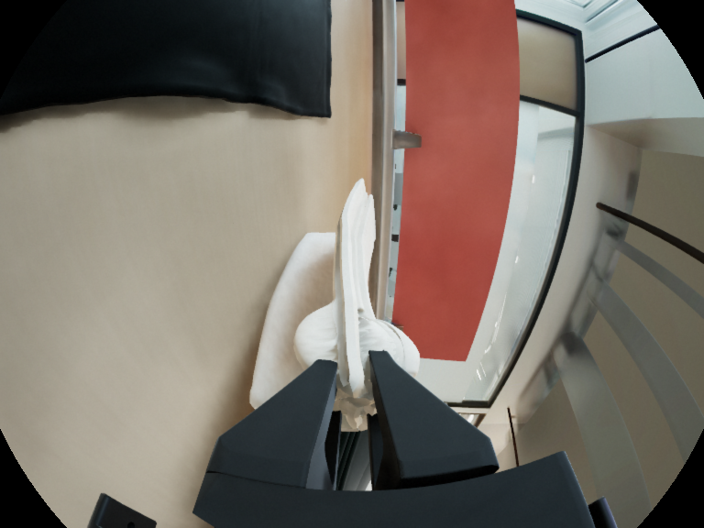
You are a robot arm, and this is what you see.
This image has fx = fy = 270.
1. Give me the range from the camera to the spot at (390, 68). (Unit: centimetres) Tell me briefly.
Estimated at 53.2 cm.
2. distance camera the spot at (464, 146)
(Unit: centimetres) Tell me briefly.
Around 60.8 cm.
3. Which has more distance from the camera: the spot at (236, 199) or the spot at (141, 196)? Tell me briefly.
The spot at (236, 199) sits farther back.
